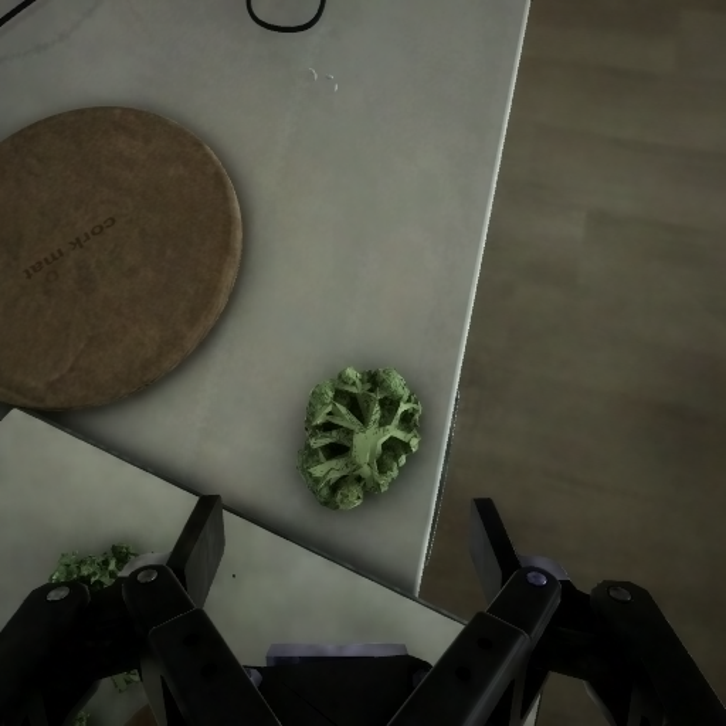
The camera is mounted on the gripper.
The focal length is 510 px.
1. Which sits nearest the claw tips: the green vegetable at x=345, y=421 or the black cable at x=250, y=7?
Go with the green vegetable.
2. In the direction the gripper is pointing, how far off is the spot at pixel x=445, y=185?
Approx. 5.5 in.
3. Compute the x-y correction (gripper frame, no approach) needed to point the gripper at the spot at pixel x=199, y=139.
The gripper should go 3.6 in left and 5.6 in up.
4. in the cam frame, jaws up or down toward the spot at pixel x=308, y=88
Move the hand up.
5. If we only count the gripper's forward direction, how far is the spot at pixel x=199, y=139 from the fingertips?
6.3 in from the fingertips.
